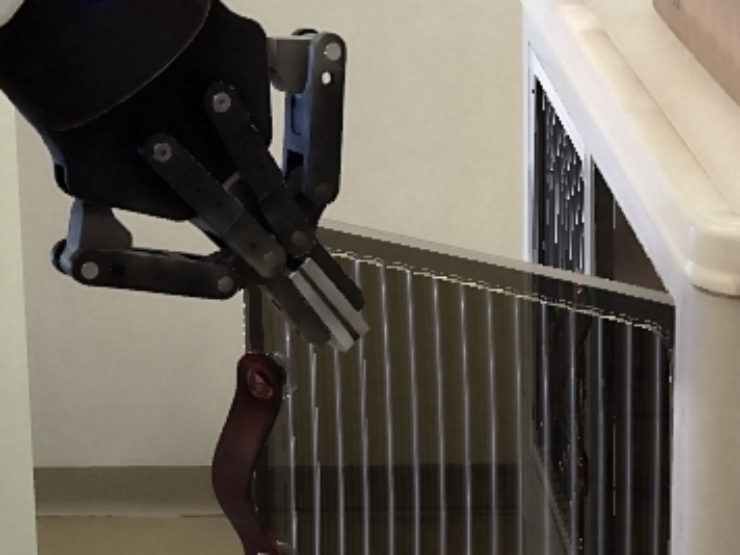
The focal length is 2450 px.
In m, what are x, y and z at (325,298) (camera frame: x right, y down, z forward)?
(-0.015, 0.007, 0.842)

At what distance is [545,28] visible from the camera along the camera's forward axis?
1.066 metres

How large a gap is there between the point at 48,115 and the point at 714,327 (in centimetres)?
22.2

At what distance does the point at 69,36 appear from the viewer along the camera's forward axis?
76.7 centimetres

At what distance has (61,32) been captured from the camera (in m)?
0.766

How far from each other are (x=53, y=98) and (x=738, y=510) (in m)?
0.251

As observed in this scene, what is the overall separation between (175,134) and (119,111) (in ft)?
0.069

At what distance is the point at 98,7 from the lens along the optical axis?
76.5 centimetres

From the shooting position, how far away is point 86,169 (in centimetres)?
80.0

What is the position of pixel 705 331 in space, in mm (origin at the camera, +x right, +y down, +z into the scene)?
(102, 16, 742)

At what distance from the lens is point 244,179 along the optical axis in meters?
0.820

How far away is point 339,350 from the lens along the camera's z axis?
85.7cm

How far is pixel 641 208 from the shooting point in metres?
0.835

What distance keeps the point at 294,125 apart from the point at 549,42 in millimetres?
234

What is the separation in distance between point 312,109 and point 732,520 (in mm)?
200

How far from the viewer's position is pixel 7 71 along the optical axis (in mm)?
781

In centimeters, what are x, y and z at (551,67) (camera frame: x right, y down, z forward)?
(7.9, -9.1, 106.5)
